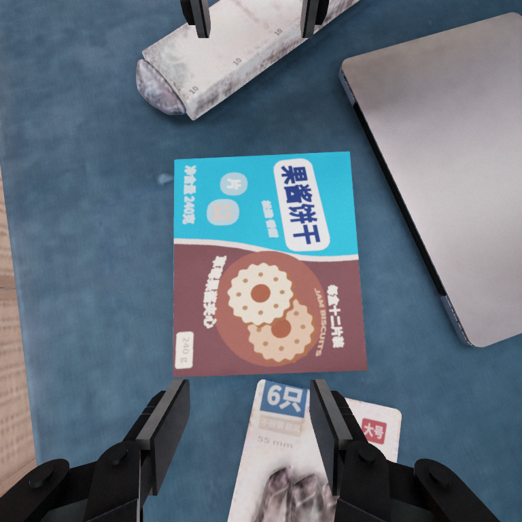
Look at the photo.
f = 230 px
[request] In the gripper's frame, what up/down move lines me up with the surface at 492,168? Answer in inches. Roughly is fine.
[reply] 6 inches up
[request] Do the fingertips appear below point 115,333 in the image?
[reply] yes
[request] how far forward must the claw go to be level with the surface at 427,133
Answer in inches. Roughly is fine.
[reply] 5 inches
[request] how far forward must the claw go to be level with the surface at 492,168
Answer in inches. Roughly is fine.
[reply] 5 inches
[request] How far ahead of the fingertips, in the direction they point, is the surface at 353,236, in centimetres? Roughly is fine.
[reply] 6 centimetres
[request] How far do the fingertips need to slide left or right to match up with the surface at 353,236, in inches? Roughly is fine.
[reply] 3 inches to the right
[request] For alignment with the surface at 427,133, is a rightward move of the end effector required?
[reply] yes
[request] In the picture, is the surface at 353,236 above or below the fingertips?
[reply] above
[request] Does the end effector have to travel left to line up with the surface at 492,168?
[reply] no
